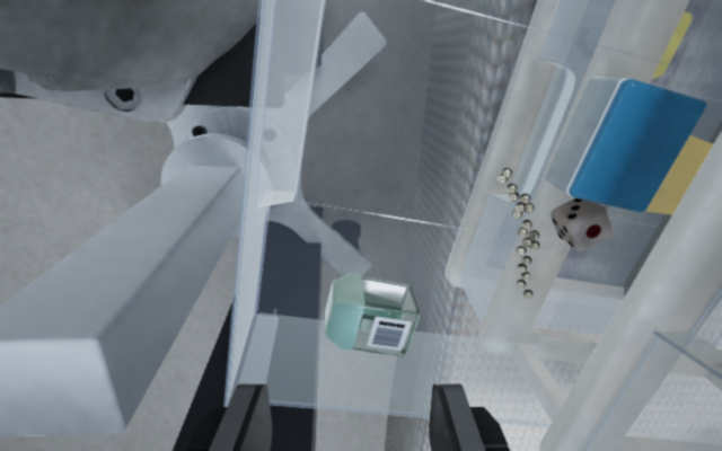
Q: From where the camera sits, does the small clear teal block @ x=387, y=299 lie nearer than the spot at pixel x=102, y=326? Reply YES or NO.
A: YES.
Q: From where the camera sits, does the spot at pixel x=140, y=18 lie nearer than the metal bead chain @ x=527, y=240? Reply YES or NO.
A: YES.
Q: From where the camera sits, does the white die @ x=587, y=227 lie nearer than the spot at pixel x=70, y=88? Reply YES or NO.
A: NO.
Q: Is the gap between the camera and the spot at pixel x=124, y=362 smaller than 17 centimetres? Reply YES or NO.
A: NO.
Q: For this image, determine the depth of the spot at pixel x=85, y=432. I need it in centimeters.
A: 24.3 centimetres.
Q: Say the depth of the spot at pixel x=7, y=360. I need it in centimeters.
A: 21.5 centimetres.
